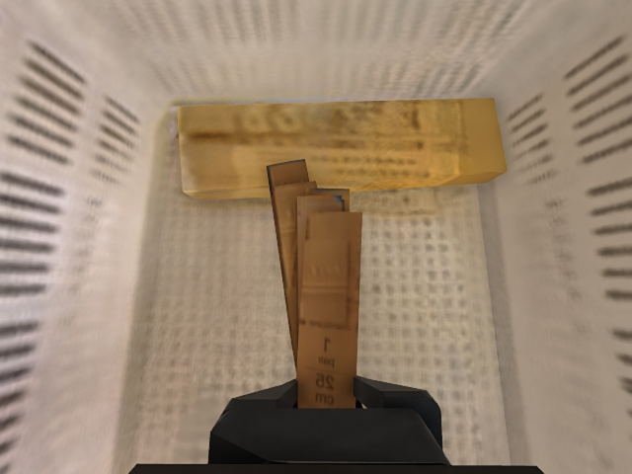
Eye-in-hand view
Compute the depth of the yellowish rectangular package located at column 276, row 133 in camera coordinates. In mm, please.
193 millimeters
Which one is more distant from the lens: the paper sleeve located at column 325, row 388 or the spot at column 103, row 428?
the spot at column 103, row 428
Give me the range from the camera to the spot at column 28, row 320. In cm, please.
12.7 centimeters
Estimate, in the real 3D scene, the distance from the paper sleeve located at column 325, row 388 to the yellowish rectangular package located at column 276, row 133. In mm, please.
189 millimeters
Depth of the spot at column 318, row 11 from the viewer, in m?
0.152 meters
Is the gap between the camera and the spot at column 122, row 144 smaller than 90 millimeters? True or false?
false
